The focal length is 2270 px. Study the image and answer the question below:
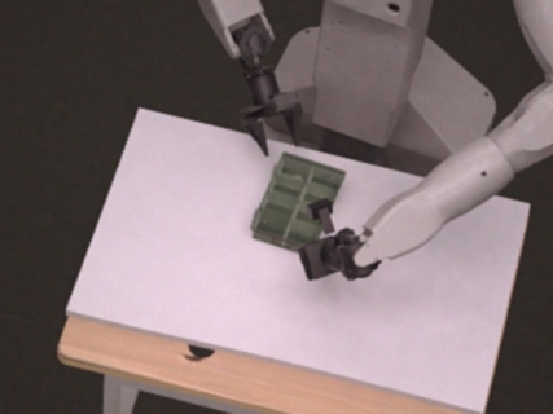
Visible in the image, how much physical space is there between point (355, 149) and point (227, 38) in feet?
1.565

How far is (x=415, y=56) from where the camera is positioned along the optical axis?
14.878ft

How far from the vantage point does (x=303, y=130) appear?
16.427 ft

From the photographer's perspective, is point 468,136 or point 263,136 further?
point 468,136

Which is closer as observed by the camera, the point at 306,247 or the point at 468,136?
the point at 306,247

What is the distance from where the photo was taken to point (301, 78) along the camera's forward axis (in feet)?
16.244

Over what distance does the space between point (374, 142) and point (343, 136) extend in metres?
0.082

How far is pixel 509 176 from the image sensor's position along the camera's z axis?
4104mm

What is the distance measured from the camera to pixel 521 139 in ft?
13.392

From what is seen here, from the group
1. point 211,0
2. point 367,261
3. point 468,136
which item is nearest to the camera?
point 367,261

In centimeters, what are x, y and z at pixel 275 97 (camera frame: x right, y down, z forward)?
(-0.2, -20.9, 434.5)

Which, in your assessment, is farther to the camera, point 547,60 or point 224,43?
point 224,43

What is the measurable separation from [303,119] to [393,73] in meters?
0.534

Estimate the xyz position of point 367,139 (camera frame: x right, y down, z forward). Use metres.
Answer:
(0.186, -0.140, 4.669)

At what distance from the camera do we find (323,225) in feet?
13.768

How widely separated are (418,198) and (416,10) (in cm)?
42.8

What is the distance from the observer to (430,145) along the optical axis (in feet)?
16.071

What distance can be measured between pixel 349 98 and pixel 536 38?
606mm

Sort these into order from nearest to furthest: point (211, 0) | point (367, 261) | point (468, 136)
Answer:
point (367, 261) < point (211, 0) < point (468, 136)

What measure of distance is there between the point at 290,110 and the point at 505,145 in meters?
0.514

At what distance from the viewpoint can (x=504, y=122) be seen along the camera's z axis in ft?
13.645

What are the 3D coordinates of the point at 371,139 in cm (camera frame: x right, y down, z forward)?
(19.4, -14.0, 466.5)

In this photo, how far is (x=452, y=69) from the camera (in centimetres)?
496.1
